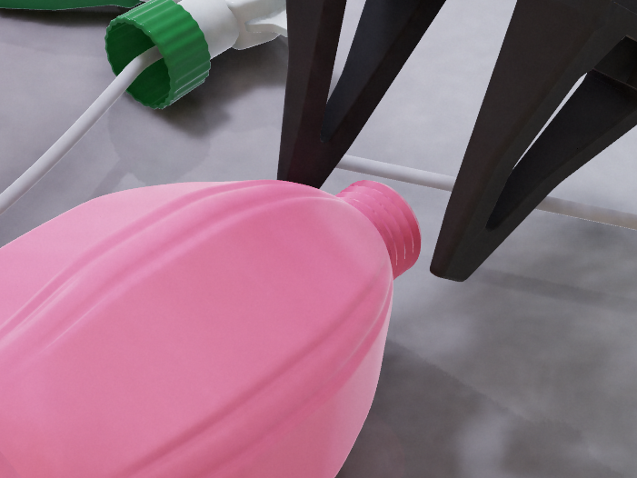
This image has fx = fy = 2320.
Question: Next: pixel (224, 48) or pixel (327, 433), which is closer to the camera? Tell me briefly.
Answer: Pixel (327, 433), I think.

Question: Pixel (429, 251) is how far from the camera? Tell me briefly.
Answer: About 61.6 cm.

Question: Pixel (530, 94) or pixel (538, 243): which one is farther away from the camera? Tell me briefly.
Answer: Pixel (538, 243), by depth.

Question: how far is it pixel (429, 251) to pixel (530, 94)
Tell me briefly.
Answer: Around 10.8 cm, point to point.

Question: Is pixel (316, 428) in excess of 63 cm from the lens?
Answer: Nope

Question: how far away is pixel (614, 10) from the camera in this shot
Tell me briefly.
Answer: About 50.5 cm from the camera.

